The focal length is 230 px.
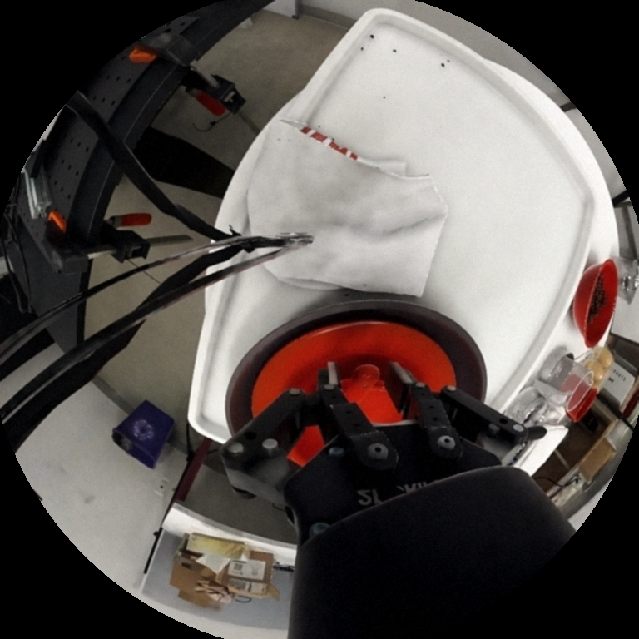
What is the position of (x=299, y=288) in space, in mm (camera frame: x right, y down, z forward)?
(-21, -32, 231)

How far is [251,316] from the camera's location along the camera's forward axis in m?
0.243

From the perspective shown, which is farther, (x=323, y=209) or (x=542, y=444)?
(x=542, y=444)

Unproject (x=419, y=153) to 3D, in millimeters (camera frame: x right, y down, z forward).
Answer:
(102, -169, 176)

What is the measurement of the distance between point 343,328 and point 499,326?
0.220m

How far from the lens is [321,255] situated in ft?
0.659

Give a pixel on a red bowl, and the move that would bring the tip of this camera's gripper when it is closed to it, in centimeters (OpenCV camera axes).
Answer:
[577, 314], offset (40.1, -5.0, 4.2)

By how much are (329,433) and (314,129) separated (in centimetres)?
25.0

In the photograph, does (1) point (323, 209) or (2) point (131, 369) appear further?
(2) point (131, 369)

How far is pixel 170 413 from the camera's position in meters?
1.296

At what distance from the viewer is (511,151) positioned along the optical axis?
15.7 centimetres

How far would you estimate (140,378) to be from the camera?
3.927 feet

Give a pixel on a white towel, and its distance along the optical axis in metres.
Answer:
[354, 231], 0.201 metres

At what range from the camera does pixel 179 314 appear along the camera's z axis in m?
1.019

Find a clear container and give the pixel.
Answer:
(565, 383)

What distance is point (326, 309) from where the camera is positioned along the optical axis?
0.178 metres

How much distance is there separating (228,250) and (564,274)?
0.439m

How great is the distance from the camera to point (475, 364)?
20.6 centimetres

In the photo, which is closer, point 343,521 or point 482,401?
point 343,521

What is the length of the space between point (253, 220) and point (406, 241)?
136 millimetres
